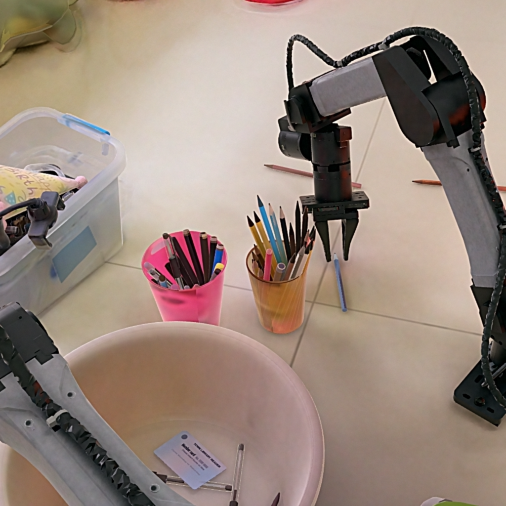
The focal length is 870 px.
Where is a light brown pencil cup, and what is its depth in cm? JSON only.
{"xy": [288, 305], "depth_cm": 121.3}
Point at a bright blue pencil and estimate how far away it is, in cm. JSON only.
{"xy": [270, 230], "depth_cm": 121.2}
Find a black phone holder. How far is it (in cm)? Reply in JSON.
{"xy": [39, 207], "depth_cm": 109.3}
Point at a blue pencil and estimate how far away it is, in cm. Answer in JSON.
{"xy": [340, 290], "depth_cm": 130.9}
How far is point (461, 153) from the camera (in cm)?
104.8
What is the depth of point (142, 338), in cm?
108.6
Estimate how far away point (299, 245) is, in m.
1.213
